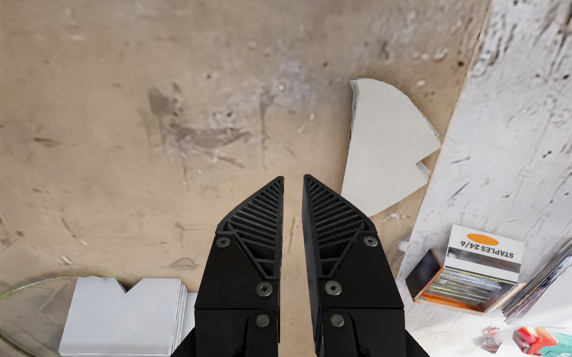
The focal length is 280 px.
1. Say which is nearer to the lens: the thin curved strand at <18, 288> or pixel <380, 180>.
Pixel <380, 180>.
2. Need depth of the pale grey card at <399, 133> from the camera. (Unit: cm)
About 17.1 centimeters.
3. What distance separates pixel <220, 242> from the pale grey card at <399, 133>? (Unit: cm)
About 12.8 centimeters.
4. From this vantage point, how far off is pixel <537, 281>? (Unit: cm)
About 25.0 centimeters.
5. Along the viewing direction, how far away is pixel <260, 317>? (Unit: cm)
About 7.5 centimeters.
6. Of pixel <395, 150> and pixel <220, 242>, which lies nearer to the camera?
Pixel <220, 242>.
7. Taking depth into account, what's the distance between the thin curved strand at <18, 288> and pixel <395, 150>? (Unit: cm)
About 35.3 centimeters.
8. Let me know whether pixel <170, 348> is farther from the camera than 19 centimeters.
Yes.
